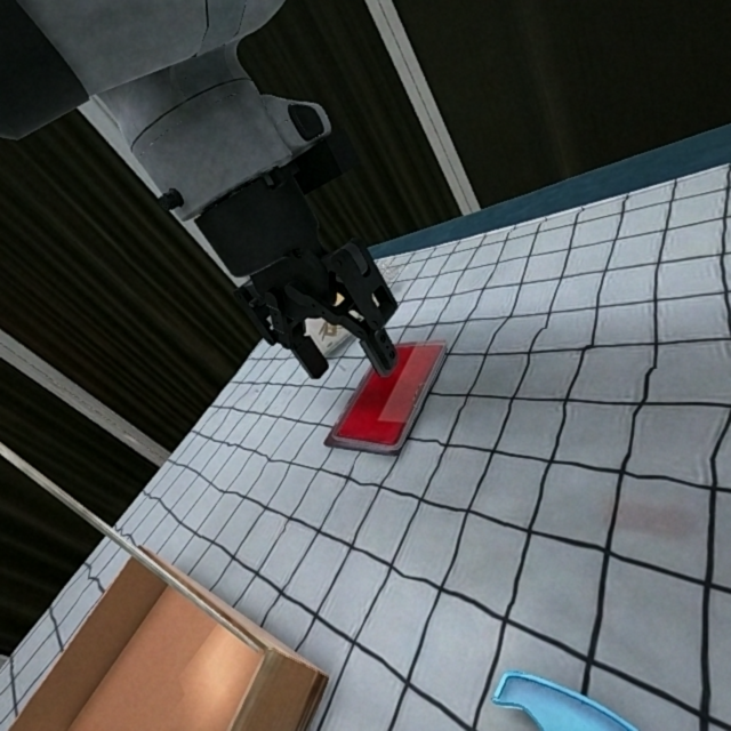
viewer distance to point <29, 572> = 63.3 centimeters
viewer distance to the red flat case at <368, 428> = 34.1 centimeters
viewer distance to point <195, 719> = 24.6 centimeters
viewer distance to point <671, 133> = 73.9 centimeters
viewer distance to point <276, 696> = 19.9 centimeters
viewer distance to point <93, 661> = 30.7 centimeters
